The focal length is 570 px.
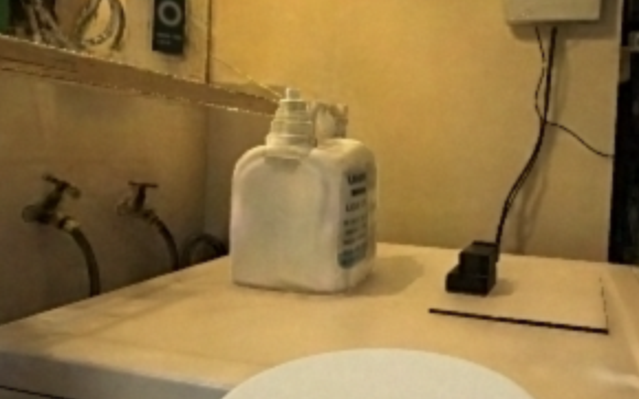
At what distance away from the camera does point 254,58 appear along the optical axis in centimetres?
131.1

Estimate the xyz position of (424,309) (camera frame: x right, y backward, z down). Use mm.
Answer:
(126, -672, 131)

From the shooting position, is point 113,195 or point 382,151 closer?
point 113,195

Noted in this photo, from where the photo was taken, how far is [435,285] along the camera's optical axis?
790 millimetres

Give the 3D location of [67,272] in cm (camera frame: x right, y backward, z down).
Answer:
(-41.4, -103.1, 11.9)

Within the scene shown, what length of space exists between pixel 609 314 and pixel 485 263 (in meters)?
0.162

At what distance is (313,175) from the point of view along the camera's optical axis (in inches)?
28.37

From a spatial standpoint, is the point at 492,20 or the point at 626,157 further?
the point at 626,157

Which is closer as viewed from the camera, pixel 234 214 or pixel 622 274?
pixel 234 214

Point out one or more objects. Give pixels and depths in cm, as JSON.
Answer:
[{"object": "large white jug", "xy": [276, 190], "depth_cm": 73.8}, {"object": "small black block", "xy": [481, 270], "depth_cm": 73.5}]

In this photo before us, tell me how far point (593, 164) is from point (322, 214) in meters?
0.634

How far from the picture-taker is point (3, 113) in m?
0.897

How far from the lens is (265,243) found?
751 mm

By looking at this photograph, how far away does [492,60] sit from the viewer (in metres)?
1.113

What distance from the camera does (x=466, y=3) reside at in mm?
1125

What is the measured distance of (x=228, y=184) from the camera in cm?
135.7

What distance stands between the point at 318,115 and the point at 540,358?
45.9cm

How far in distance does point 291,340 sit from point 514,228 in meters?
0.698
